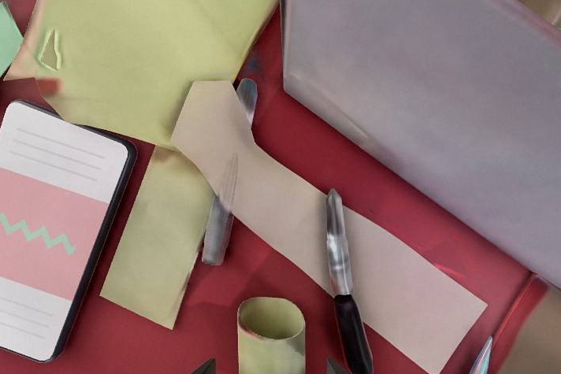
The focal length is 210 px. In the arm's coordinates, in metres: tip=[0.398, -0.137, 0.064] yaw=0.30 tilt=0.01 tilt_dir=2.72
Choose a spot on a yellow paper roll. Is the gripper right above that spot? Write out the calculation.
Yellow paper roll: at (276, 323)
Spot straight below the gripper: (273, 339)
Offset right in the image ≈ 0.002 m
Offset up in the image ≈ 0.010 m
Image right, in the arm's axes = (cos(yaw), sin(yaw)) = (cos(0.30), sin(0.30)) = (0.955, 0.296)
Image up, in the arm's axes = (-sin(yaw), cos(yaw)) = (-0.296, 0.955)
Move = offset right × image right + offset up × image up = 0.002 × (0.955, 0.296) + 0.010 × (-0.296, 0.955) = (-0.001, 0.010) m
Target = tip + move = (0.398, -0.137) + (-0.001, 0.010) = (0.397, -0.127) m
Distance to move = √((-0.001)² + 0.010²) = 0.010 m
Lined up (within 0.02 m)? 0.010 < 0.02, so yes
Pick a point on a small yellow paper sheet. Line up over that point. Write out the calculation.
Small yellow paper sheet: at (173, 198)
Spot straight below the gripper: (273, 339)
Offset right in the image ≈ -0.063 m
Offset up in the image ≈ 0.088 m
Image right, in the arm's axes = (cos(yaw), sin(yaw)) = (cos(0.30), sin(0.30)) = (0.955, 0.296)
Image up, in the arm's axes = (-sin(yaw), cos(yaw)) = (-0.296, 0.955)
Move = offset right × image right + offset up × image up = -0.063 × (0.955, 0.296) + 0.088 × (-0.296, 0.955) = (-0.086, 0.065) m
Target = tip + move = (0.398, -0.137) + (-0.086, 0.065) = (0.312, -0.072) m
Distance to move = √((-0.086)² + 0.065²) = 0.108 m
Lined up before moving (within 0.02 m)? 0.108 ≥ 0.02, so no
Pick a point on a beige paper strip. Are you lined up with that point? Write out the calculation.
Beige paper strip: at (265, 180)
Spot straight below the gripper: (273, 339)
Offset right in the image ≈ -0.005 m
Offset up in the image ≈ 0.099 m
Image right, in the arm's axes = (cos(yaw), sin(yaw)) = (cos(0.30), sin(0.30)) = (0.955, 0.296)
Image up, in the arm's axes = (-sin(yaw), cos(yaw)) = (-0.296, 0.955)
Move = offset right × image right + offset up × image up = -0.005 × (0.955, 0.296) + 0.099 × (-0.296, 0.955) = (-0.034, 0.093) m
Target = tip + move = (0.398, -0.137) + (-0.034, 0.093) = (0.364, -0.044) m
Distance to move = √((-0.034)² + 0.093²) = 0.099 m
Lined up (within 0.02 m)? 0.099 ≥ 0.02, so no
